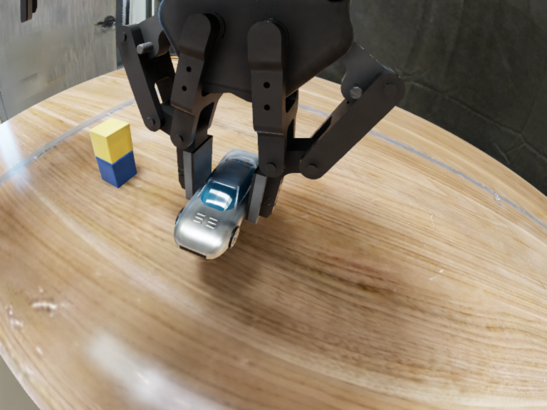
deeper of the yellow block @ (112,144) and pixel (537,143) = Pixel (537,143).
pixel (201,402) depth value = 3.8 inches.
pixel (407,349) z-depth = 5.2 inches.
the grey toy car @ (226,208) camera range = 5.2 inches.
